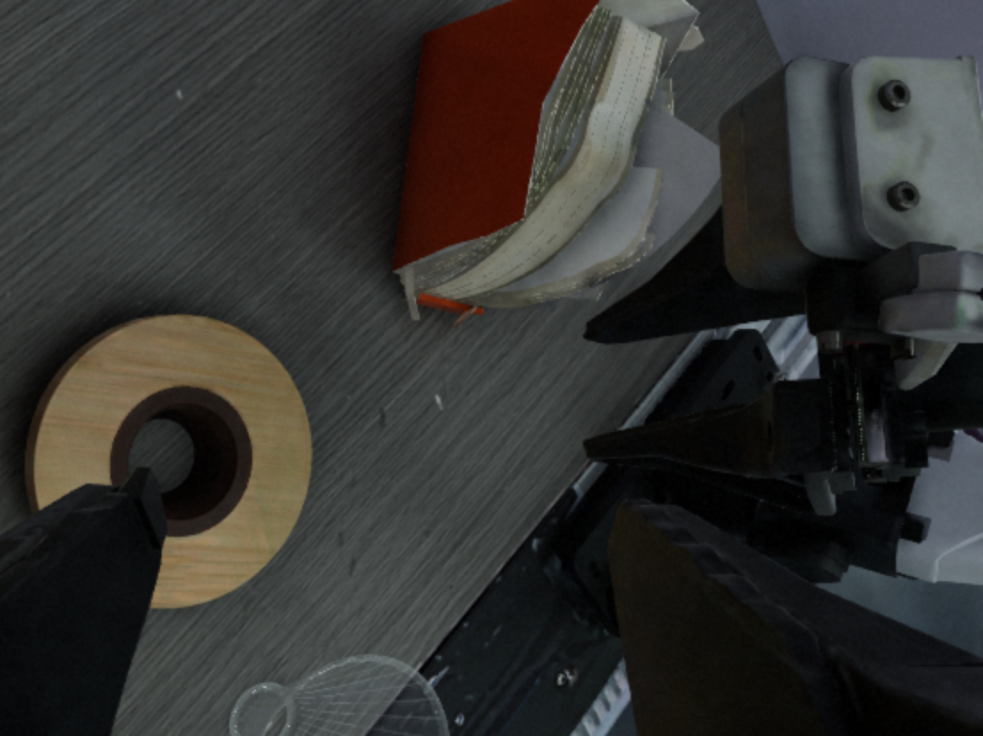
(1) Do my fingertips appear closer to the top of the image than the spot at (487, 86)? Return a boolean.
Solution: False
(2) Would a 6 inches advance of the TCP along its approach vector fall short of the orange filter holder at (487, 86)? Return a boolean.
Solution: True
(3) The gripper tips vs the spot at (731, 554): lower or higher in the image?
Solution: Higher
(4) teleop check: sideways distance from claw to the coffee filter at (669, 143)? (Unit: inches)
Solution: Right by 4.3 inches
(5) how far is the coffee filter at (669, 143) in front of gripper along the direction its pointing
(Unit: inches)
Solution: 11.2 inches
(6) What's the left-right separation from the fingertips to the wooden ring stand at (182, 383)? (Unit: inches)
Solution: Left by 3.6 inches
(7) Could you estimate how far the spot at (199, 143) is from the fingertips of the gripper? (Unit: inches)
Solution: 13.9 inches
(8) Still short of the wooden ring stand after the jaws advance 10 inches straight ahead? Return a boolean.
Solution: False
